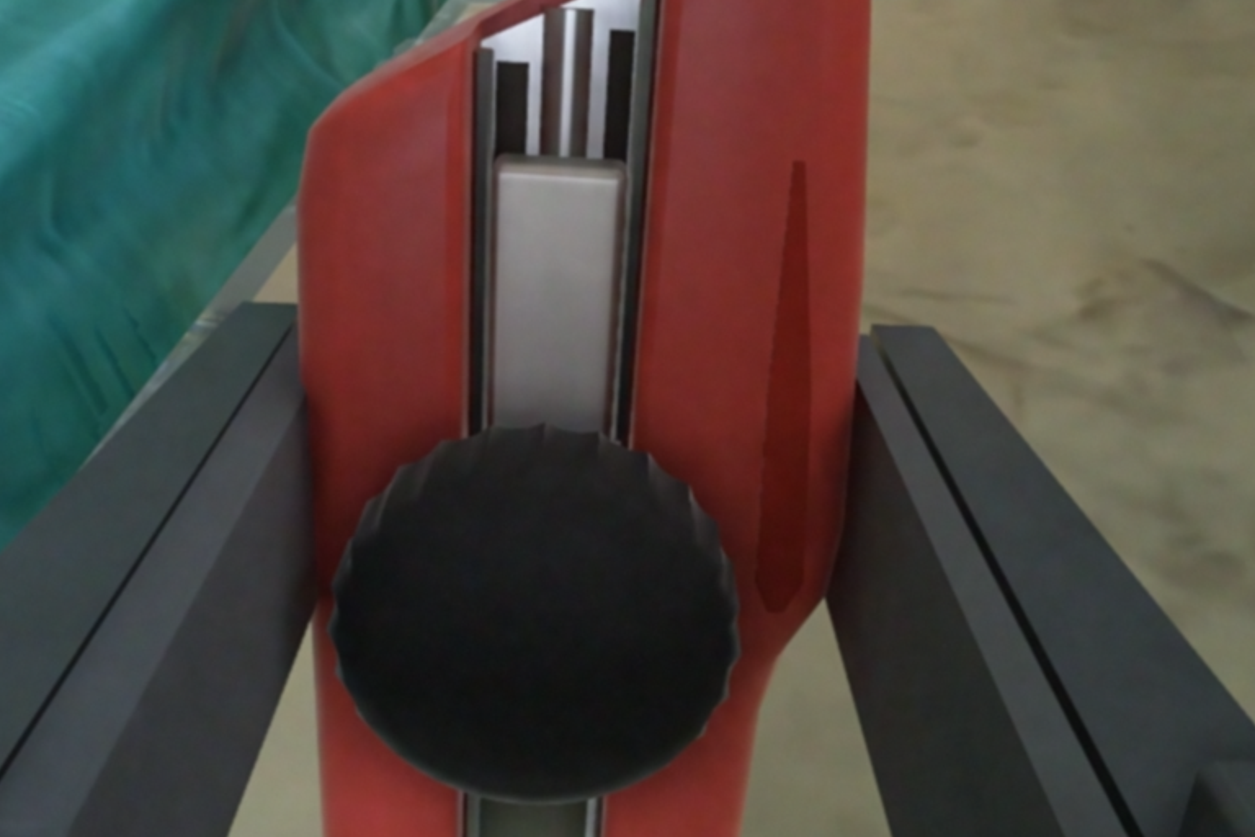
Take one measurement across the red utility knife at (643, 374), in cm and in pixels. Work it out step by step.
Real size ≈ 3.1 cm
Edge pixels: (299, 374), (856, 374)
Size in pixels = 856 - 299 = 557 px
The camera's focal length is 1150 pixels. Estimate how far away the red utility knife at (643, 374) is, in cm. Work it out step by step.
Depth = focal length × real size / size in pixels = 1150 × 3.1 / 557 = 6.4 cm
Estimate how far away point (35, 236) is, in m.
0.529
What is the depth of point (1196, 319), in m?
0.424
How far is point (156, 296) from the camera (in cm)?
59.6
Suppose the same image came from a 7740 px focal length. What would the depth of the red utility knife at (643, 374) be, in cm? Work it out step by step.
Depth = focal length × real size / size in pixels = 7740 × 3.1 / 557 = 43.1 cm
